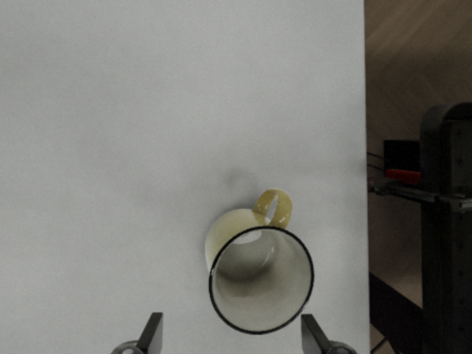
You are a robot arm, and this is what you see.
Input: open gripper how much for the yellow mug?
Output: 9.1 cm
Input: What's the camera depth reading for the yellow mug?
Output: 32.2 cm
